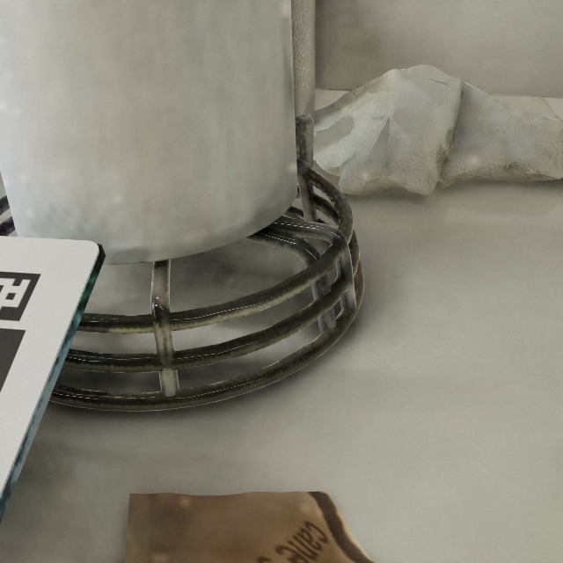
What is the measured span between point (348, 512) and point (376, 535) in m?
0.01

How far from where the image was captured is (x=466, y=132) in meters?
0.40

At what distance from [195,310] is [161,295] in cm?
1.2

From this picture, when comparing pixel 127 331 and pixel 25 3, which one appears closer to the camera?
pixel 25 3

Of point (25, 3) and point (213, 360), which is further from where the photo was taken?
point (213, 360)

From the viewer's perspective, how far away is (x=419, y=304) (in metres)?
0.29

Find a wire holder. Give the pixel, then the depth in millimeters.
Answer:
(160, 315), 221 millimeters

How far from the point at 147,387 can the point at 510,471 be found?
0.402 ft

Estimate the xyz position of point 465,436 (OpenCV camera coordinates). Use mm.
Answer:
(58, 49, 222)

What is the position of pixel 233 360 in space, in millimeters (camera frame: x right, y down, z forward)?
(-18, 29, 258)

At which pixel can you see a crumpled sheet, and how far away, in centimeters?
(397, 111), 35.8 centimeters

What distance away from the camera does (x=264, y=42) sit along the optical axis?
0.737ft

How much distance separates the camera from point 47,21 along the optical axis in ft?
0.65

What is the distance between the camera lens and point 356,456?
216 mm

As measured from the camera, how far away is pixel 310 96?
52.3 centimetres

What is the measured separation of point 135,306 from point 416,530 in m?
0.15

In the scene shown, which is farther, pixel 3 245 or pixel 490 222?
pixel 490 222

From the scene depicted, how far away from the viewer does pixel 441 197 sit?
37.3 centimetres

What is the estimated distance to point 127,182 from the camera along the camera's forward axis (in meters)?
0.22
